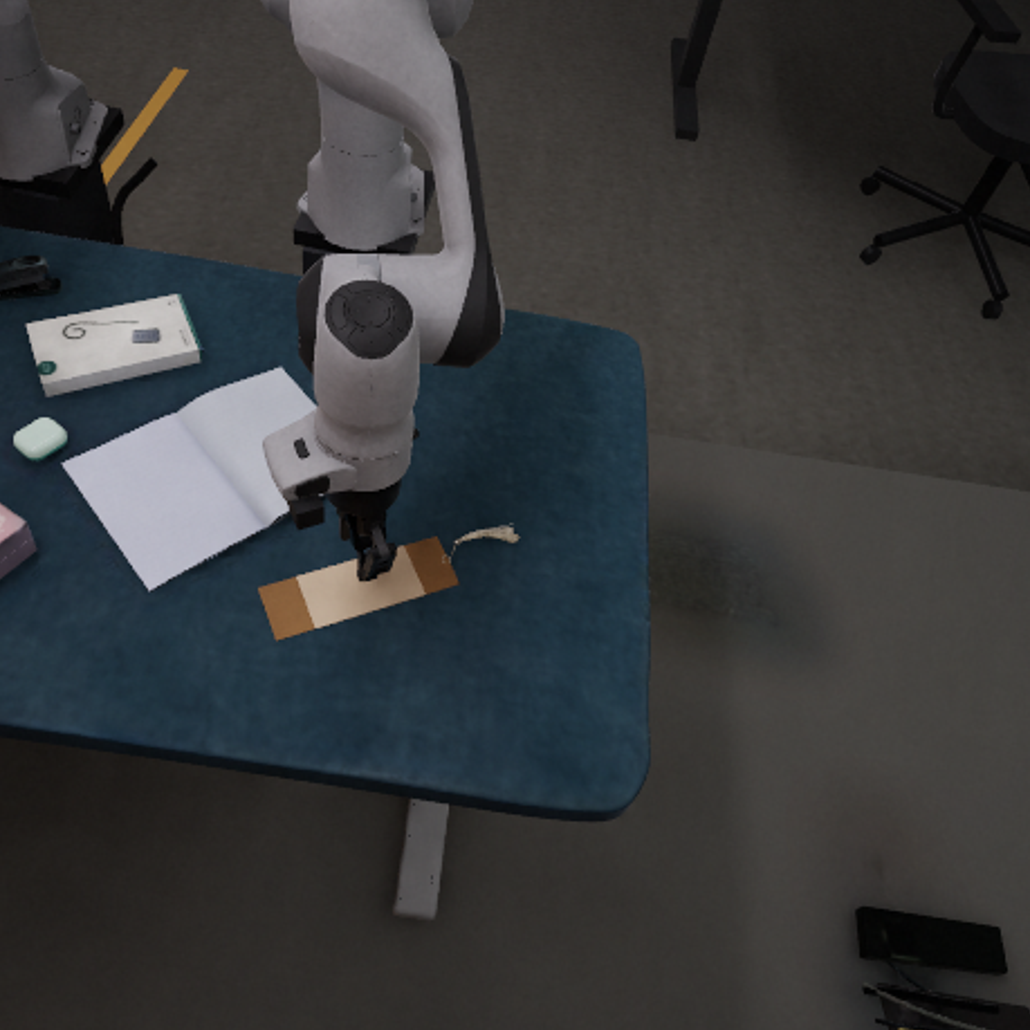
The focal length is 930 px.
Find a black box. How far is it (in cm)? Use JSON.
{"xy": [905, 932], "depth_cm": 157.8}
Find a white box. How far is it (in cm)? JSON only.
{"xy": [97, 357], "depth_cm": 114.3}
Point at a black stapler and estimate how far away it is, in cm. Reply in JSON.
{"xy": [19, 270], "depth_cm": 118.7}
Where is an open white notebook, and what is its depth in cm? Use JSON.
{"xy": [151, 474], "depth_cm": 107.0}
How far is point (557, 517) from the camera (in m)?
1.111
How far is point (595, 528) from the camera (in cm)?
110.7
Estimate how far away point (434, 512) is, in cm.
109.3
